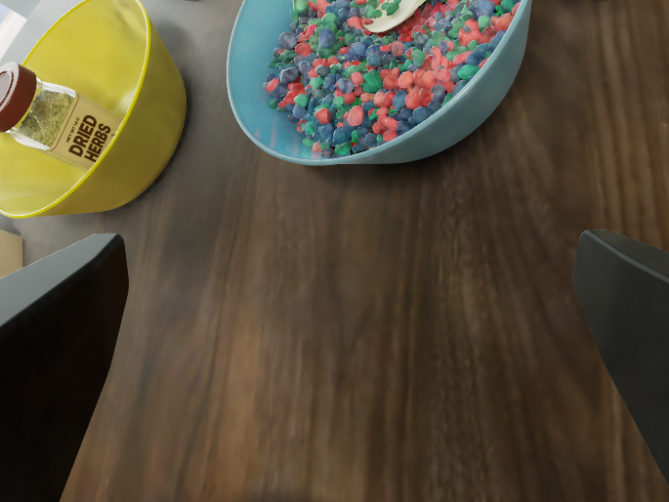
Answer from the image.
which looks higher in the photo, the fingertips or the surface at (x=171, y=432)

the fingertips

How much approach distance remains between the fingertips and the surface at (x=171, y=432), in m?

0.206 m

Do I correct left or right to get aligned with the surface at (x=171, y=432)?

left

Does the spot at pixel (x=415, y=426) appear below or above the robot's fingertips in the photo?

below

